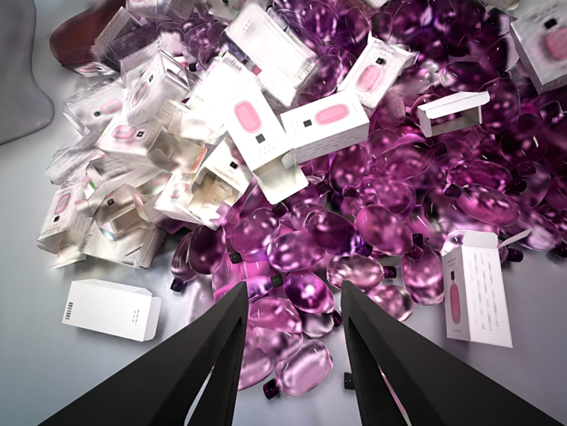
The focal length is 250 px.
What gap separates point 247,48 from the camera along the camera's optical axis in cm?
30.6

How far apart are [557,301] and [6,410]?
1.996 ft

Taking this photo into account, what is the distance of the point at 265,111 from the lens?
24.6cm

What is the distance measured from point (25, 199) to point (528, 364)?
2.246 feet

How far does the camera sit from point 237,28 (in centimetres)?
30.1

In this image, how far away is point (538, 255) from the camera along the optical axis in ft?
0.905

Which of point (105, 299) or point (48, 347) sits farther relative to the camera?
point (48, 347)

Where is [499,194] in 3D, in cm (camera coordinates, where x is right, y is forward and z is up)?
(22.6, 26.5, 2.0)

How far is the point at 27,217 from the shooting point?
1.279ft

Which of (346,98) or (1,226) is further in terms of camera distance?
(1,226)

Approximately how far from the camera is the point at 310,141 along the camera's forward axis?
24.6 cm

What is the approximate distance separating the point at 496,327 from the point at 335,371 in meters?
0.148

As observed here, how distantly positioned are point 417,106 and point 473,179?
104 mm

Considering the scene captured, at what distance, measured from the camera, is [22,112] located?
0.466m

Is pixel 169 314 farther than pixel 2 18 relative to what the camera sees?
No

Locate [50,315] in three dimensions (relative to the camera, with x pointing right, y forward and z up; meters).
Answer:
(-0.298, 0.325, -0.131)

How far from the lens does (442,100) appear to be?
0.280 m

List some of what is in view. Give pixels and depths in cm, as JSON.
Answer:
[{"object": "pink bottle", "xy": [392, 239], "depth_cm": 24.3}, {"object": "dark purple bottle", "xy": [346, 236], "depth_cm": 25.0}, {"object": "tall white box", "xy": [259, 34], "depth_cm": 30.0}]
